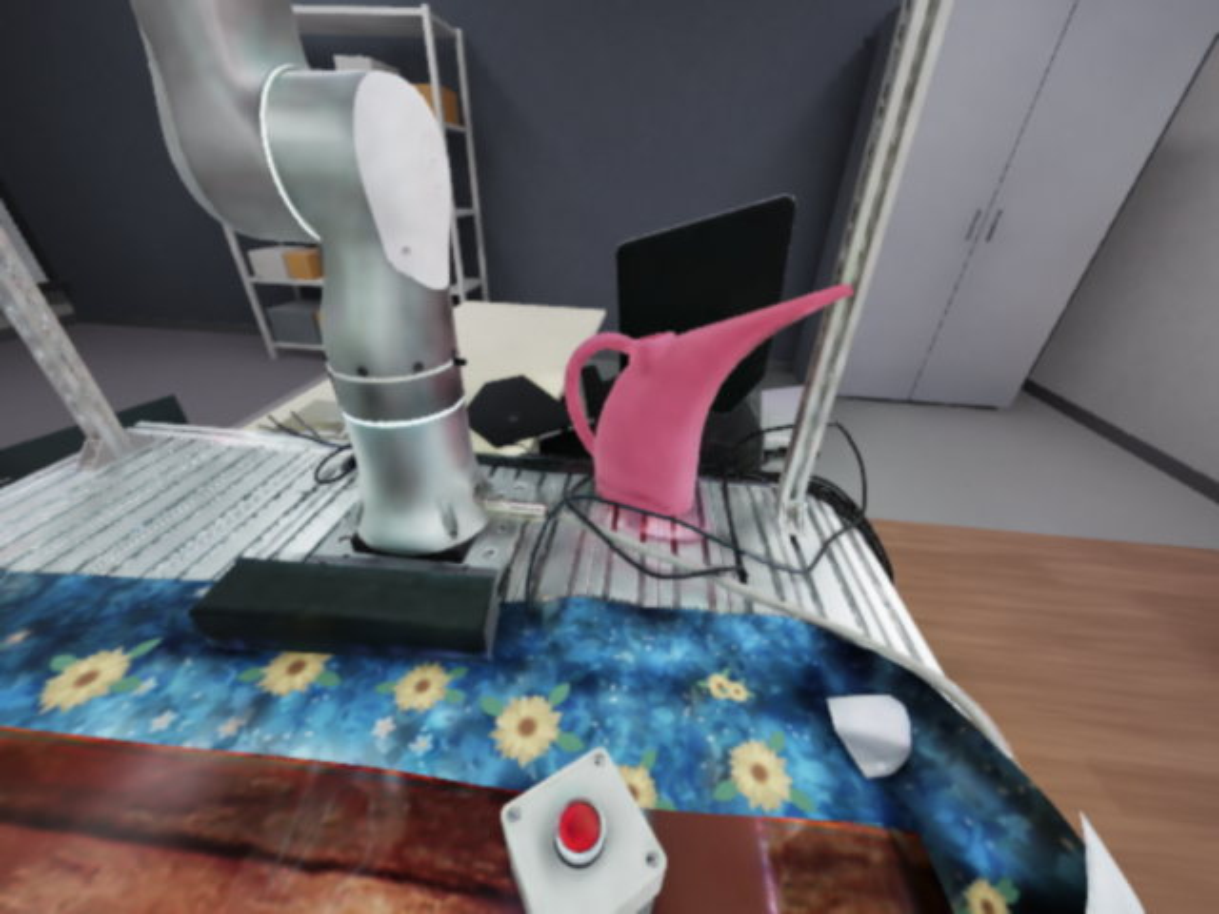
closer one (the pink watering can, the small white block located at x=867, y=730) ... the small white block
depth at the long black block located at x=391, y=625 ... 40.7 cm
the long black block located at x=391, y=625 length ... 27.7 cm
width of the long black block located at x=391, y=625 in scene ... 8.4 cm
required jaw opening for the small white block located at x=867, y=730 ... 6.0 cm
